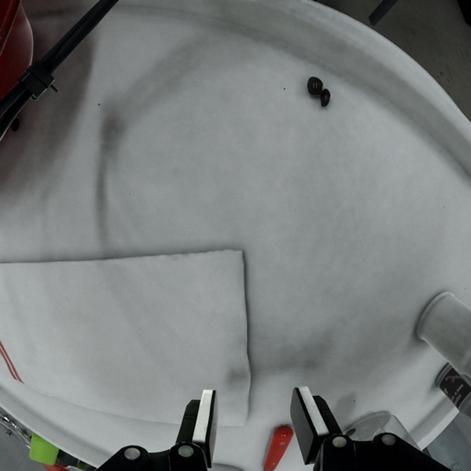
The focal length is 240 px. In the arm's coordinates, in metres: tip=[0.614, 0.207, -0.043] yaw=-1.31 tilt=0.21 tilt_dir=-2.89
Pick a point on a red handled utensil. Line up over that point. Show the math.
Red handled utensil: at (278, 443)
Going straight down, the gripper lands at: (251, 363)
Offset right in the picture ≈ 0.025 m
Offset up in the picture ≈ -0.093 m
Picture right, in the arm's axes = (cos(yaw), sin(yaw)) = (cos(-1.31), sin(-1.31)) = (0.258, -0.966)
Picture up, in the arm's axes = (-sin(yaw), cos(yaw)) = (0.966, 0.258)
Move = offset right × picture right + offset up × picture up = 0.025 × (0.258, -0.966) + (-0.093) × (0.966, 0.258) = (-0.083, -0.048) m
Goal = tip + move = (0.614, 0.207) + (-0.083, -0.048) = (0.531, 0.159) m
Distance to move = √((-0.083)² + (-0.048)²) = 0.096 m
Already lined up (within 0.02 m)? 0.096 ≥ 0.02, so no
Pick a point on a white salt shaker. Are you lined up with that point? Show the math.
White salt shaker: at (443, 317)
Going straight down, the gripper lands at: (251, 363)
Offset right in the picture ≈ 0.124 m
Offset up in the picture ≈ 0.031 m
Picture right, in the arm's axes = (cos(yaw), sin(yaw)) = (cos(-1.31), sin(-1.31)) = (0.258, -0.966)
Picture up, in the arm's axes = (-sin(yaw), cos(yaw)) = (0.966, 0.258)
Move = offset right × picture right + offset up × picture up = 0.124 × (0.258, -0.966) + 0.031 × (0.966, 0.258) = (0.062, -0.112) m
Goal = tip + move = (0.614, 0.207) + (0.062, -0.112) = (0.676, 0.095) m
Distance to move = √(0.062² + (-0.112)²) = 0.128 m
Lined up (within 0.02 m)? 0.128 ≥ 0.02, so no
